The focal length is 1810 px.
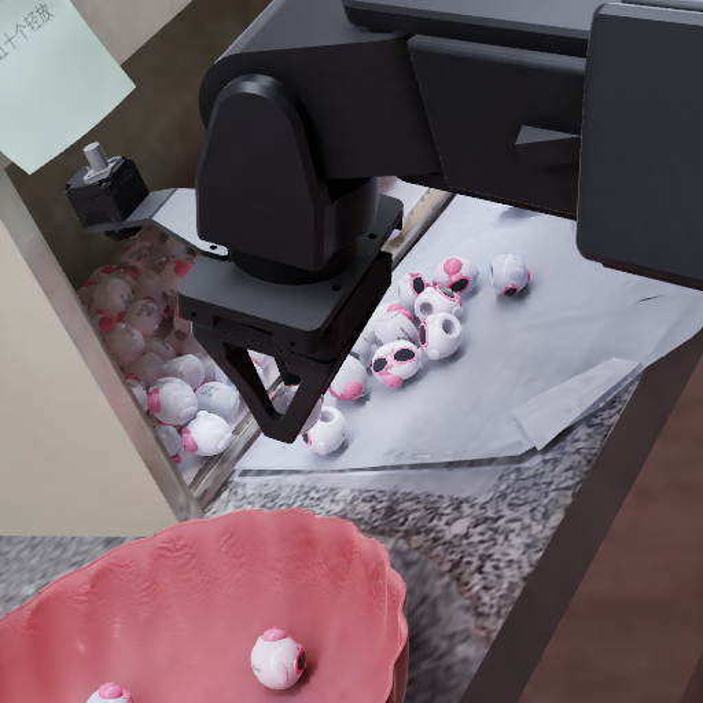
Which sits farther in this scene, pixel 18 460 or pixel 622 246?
pixel 18 460

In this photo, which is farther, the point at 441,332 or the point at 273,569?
the point at 441,332

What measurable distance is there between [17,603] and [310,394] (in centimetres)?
25.3

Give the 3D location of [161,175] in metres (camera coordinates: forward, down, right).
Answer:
(1.306, -0.127, -0.137)

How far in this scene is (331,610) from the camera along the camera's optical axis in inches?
31.47

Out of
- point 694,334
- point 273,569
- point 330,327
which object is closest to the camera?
point 330,327

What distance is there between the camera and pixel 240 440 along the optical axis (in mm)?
973

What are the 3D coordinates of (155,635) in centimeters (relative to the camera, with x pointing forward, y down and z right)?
(84.5, 13.2, -9.1)

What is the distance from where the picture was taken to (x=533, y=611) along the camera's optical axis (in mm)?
787

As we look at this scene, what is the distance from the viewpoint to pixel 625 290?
3.137 ft

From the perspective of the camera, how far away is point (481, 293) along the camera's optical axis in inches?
40.20

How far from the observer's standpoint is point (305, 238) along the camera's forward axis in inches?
28.37

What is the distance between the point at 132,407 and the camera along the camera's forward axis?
908 millimetres

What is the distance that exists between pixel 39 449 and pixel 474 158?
380 millimetres

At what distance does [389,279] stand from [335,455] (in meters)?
0.16

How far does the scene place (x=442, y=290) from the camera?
0.99 metres

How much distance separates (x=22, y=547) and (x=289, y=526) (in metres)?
0.24

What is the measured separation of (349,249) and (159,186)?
568mm

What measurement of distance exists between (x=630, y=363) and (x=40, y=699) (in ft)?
1.07

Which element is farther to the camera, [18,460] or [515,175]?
[18,460]

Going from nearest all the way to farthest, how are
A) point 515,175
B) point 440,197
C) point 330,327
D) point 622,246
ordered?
point 622,246 < point 515,175 < point 330,327 < point 440,197

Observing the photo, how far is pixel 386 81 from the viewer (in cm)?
67.1

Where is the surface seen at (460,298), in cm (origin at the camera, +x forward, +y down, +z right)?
(100.2, -2.9, 6.0)
